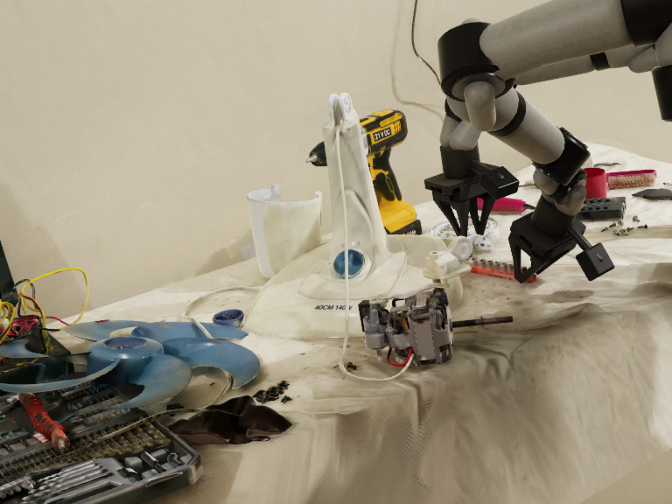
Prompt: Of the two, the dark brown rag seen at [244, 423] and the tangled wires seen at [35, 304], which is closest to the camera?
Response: the dark brown rag

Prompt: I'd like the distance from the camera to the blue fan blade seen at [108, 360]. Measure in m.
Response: 2.08 meters

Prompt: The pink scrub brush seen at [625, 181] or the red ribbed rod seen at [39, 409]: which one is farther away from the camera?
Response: the pink scrub brush

